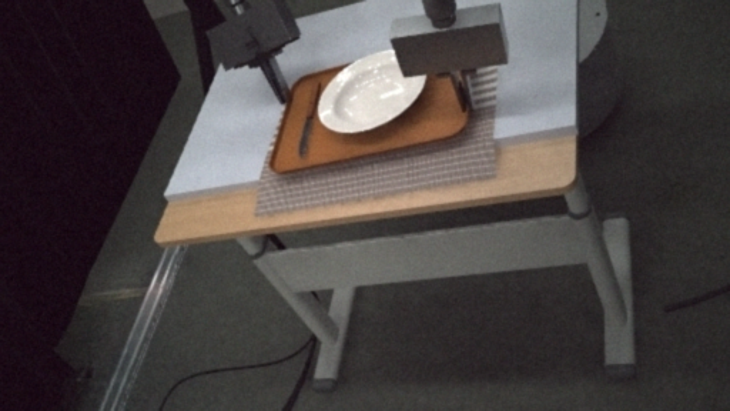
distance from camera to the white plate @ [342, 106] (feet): 4.7
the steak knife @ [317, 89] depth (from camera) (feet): 5.0
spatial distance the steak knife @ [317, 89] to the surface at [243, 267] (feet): 3.2
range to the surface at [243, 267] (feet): 7.8
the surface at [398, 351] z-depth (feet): 6.4
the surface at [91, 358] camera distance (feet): 7.8
